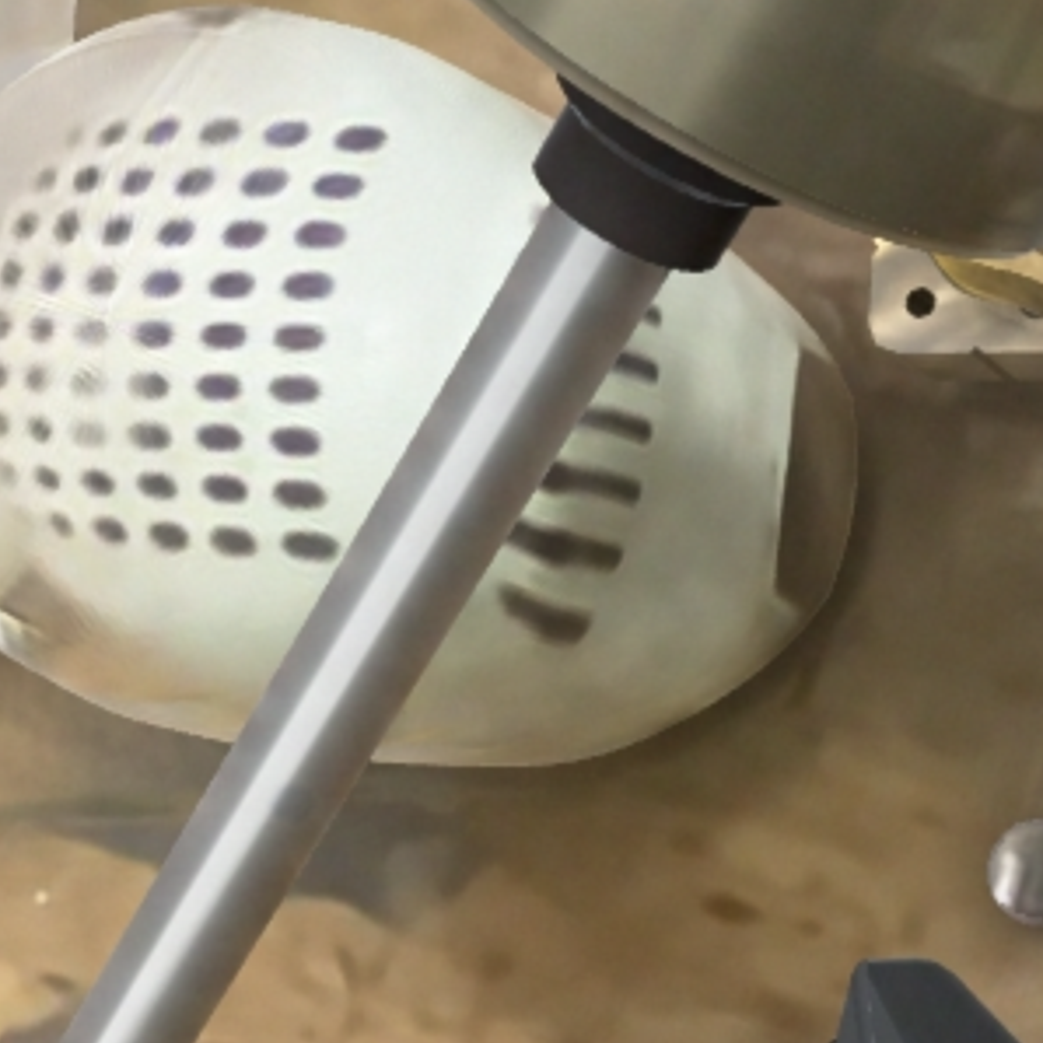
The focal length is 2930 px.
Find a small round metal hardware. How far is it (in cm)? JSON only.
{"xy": [1034, 869], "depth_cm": 44.7}
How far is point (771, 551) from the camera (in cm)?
43.8
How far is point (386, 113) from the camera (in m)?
0.374
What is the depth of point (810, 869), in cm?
47.3
